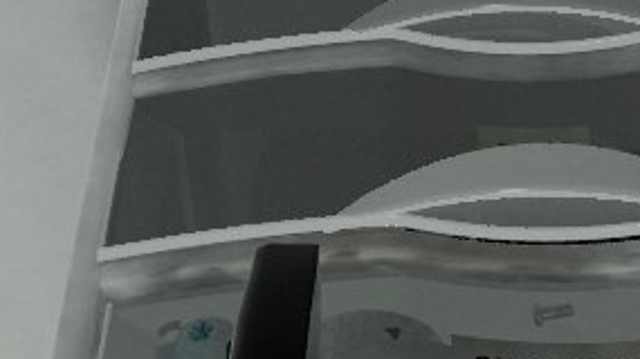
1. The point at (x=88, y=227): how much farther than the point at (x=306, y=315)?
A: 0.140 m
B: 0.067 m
A
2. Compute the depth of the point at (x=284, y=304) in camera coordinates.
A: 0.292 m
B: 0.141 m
B
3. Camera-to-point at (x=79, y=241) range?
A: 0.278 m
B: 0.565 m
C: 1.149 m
A
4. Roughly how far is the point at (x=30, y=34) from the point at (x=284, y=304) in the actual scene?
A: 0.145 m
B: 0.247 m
B
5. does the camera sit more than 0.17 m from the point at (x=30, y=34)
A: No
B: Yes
B
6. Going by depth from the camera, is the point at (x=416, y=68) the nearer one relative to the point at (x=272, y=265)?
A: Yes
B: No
B
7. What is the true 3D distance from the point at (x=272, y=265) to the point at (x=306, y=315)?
0.012 m
